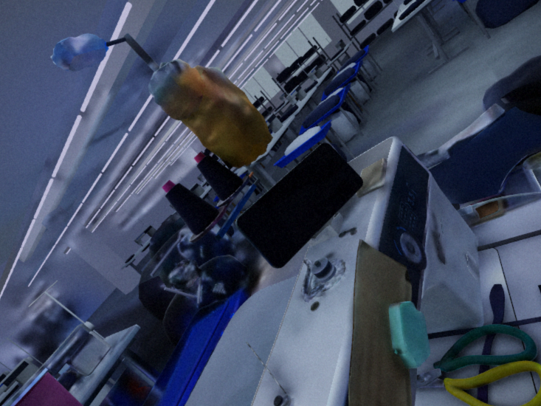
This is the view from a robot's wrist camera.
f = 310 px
Along the optical axis, what's the offset from the mint green block at (406, 347) to the surface at (473, 379) (m)? Reply in plain English. How much farther the surface at (473, 379) is than the mint green block at (406, 347) from the camera: 0.111m.
Depth comparison between the surface at (329, 365) and the dark rectangular slab at (277, 242): which is farther? Reply in plain English. Seen from the camera, of the surface at (329, 365) and the dark rectangular slab at (277, 242) the further one is the dark rectangular slab at (277, 242).
So how far away from us is the surface at (489, 290) in this picture (m)? Reply in plain English. The estimated depth of the surface at (489, 290) from the camera is 0.443m.
Guess how far the surface at (325, 175) is from the lens. I need it in m. Reply in plain English. The range from the camera to the surface at (325, 175) is 0.389m.
What's the depth to the navy cloth at (482, 173) (m)? Reply in plain English. The navy cloth at (482, 173) lies at roughly 0.611m from the camera.
How far does the surface at (418, 238) lie from the point of view of this shot (m)? Reply in plain English. From where the picture was taken, the surface at (418, 238) is about 0.372m away.
I need to know if the surface at (214, 386) is closer than 1m to the camera. True or false? True
How far are the mint green block at (406, 347) and the dark rectangular slab at (277, 242) from each other (m)? Reply in plain English. The dark rectangular slab at (277, 242) lies at a distance from the mint green block at (406, 347) of about 0.157m.
